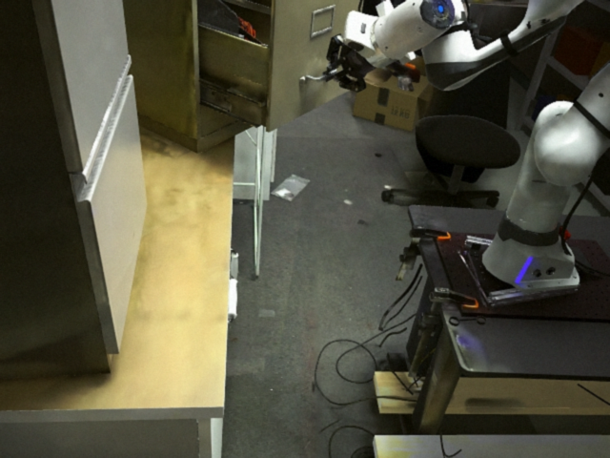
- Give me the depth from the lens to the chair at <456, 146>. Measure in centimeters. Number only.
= 241.7
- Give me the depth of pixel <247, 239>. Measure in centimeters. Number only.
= 250.1
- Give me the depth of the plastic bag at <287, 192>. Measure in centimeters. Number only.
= 284.4
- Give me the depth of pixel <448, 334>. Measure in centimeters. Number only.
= 114.8
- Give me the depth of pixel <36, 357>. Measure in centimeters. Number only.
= 75.0
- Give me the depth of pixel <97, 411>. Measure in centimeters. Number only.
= 74.7
